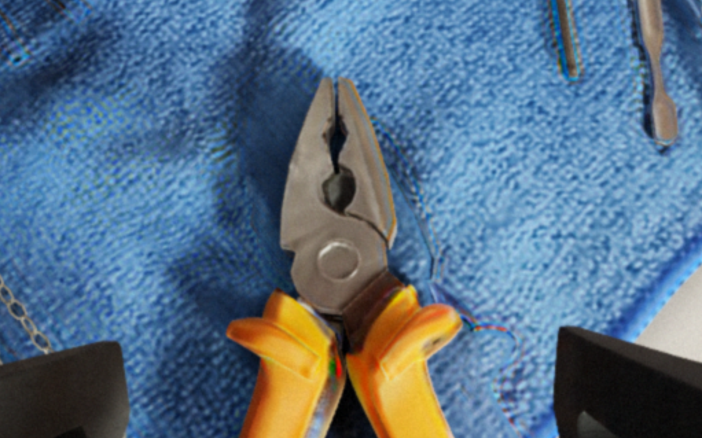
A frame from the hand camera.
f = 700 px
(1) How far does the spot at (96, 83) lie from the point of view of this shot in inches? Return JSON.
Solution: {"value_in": 7.0}
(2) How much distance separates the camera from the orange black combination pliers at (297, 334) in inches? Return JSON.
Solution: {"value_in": 5.8}
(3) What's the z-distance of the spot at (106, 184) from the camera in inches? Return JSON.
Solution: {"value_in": 6.8}
